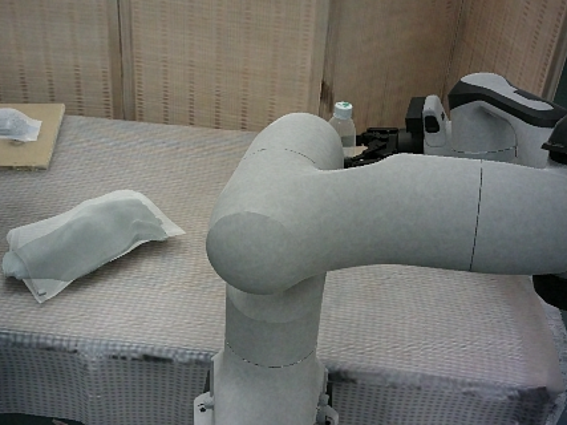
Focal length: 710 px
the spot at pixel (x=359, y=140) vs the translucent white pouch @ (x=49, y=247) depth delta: 8.7 inches
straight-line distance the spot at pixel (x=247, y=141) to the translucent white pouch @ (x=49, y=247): 23.6 inches
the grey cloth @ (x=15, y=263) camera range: 43.7 inches
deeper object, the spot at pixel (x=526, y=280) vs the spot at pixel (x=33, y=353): the spot at pixel (x=526, y=280)
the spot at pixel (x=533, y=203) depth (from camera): 25.3 inches
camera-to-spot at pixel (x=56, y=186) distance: 54.4 inches
